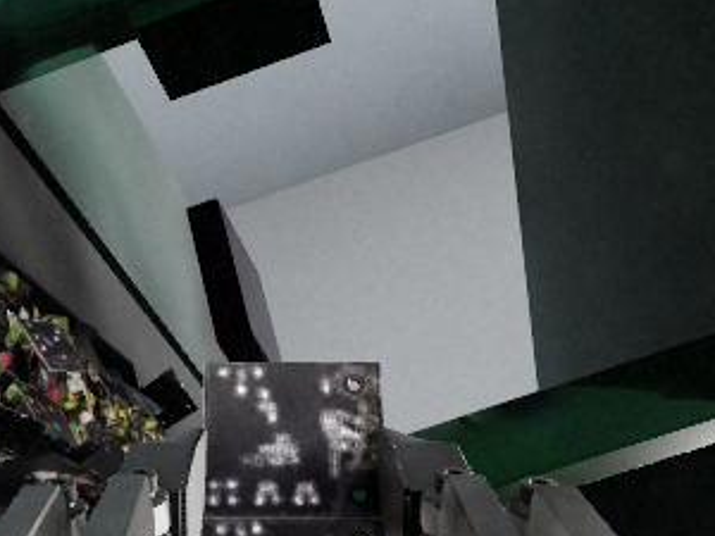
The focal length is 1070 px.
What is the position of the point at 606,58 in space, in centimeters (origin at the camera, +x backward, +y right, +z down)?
(-63.5, 14.1, -12.0)

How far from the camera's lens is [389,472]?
203 mm

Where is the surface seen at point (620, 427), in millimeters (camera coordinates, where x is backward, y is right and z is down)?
(-567, 133, 82)

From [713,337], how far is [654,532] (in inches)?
4.31

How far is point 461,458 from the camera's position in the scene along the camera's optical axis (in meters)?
0.198

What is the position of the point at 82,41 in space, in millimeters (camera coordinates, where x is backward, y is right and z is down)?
(-794, -208, -171)

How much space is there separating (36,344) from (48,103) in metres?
0.427

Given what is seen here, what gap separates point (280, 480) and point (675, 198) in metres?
0.423

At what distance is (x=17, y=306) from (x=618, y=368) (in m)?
0.348

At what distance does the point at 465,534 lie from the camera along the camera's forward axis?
0.485 feet

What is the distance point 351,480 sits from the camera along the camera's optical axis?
8.90 inches

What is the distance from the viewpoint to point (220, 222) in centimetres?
153.0

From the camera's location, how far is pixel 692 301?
632 mm

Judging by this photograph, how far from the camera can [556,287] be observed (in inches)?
43.49

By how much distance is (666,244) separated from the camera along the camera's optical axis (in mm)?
646

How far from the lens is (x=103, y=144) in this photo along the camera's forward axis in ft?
3.761
